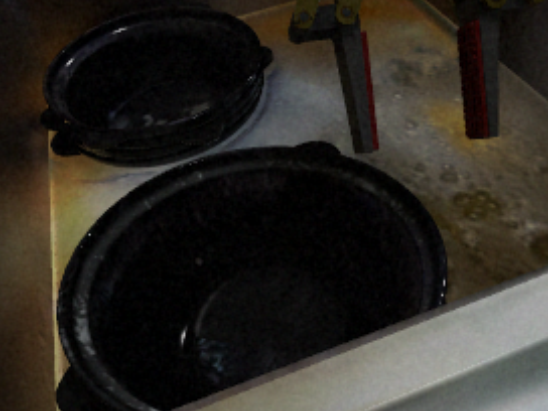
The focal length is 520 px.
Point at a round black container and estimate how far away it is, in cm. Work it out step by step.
Location: (315, 297)
Edge pixels: (203, 290), (356, 312)
Span in pixels = √((356 - 203)² + (312 - 290)²) = 155 px
Physical span ≈ 10.1 cm
Depth = focal length × physical span / span in pixels = 520 × 10.1 / 155 = 33.9 cm
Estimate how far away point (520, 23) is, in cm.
42.5
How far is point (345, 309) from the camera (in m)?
0.321
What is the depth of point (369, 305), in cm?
31.4
